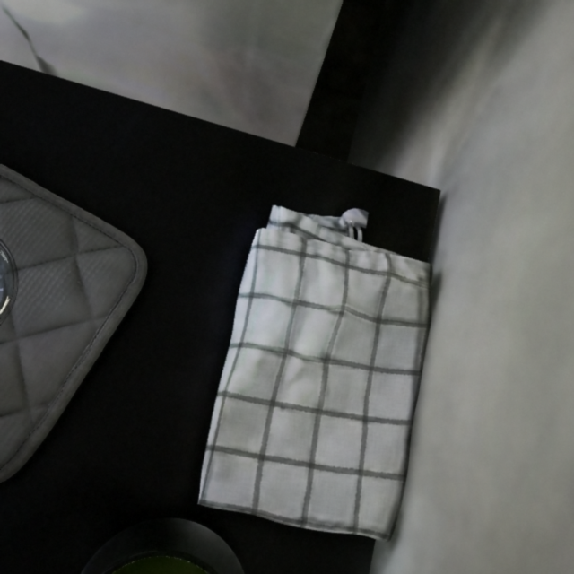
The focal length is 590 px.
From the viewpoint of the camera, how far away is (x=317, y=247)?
462 millimetres

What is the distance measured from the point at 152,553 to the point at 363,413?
0.19m

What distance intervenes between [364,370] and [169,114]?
269 mm

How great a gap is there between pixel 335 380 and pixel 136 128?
266 mm

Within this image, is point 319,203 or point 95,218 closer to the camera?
point 95,218

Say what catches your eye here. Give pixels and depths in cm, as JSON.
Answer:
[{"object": "white checked towel", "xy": [366, 322], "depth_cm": 46.3}]

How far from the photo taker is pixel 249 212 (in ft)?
1.62

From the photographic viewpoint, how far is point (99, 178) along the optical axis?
1.585ft

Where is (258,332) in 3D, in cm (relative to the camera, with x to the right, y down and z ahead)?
(-2.1, 3.4, 44.7)

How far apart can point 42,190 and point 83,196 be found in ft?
0.10

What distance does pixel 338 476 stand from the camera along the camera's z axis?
1.415 ft

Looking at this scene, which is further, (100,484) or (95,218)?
(95,218)

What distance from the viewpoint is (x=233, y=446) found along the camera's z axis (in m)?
0.43

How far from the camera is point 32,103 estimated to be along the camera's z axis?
0.49 meters

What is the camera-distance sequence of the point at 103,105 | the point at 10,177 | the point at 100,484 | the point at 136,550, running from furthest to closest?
the point at 103,105, the point at 10,177, the point at 100,484, the point at 136,550

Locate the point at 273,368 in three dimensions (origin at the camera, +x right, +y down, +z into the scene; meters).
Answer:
(-0.010, 0.061, 0.445)

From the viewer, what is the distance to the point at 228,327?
0.47 metres

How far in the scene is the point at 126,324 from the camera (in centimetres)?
45.7
